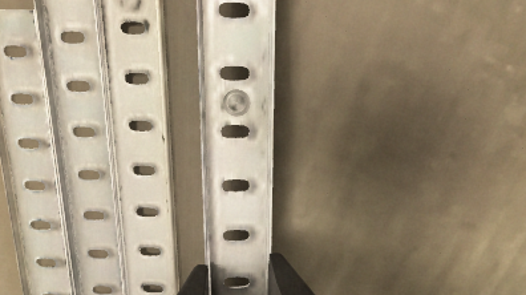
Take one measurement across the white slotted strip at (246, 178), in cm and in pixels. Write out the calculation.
Real size ≈ 1.6 cm
Edges: (201, 178), (272, 178)
Apparent size = 272 - 201 = 71 px
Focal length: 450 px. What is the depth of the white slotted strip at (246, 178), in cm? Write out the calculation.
Depth = focal length * real size / apparent size = 450 * 1.6 / 71 = 10.1 cm
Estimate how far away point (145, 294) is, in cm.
14.1
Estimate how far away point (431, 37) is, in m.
0.117
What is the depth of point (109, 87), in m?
0.121
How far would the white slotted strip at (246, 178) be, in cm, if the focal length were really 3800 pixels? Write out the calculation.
Depth = focal length * real size / apparent size = 3800 * 1.6 / 71 = 85.6 cm
